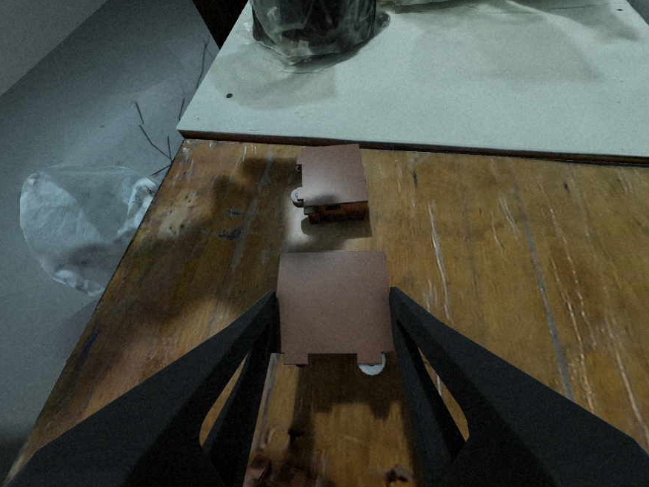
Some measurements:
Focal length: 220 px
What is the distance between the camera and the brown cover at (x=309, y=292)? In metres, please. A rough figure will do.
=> Estimated at 0.11 m.
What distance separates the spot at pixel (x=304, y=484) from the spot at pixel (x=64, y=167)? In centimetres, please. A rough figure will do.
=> About 87 cm.
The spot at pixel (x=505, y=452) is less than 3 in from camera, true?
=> Yes
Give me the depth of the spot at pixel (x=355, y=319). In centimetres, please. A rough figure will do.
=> 11 cm, roughly.
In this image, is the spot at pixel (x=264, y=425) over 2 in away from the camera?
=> Yes
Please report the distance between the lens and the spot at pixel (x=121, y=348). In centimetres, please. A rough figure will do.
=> I'd say 17 cm.
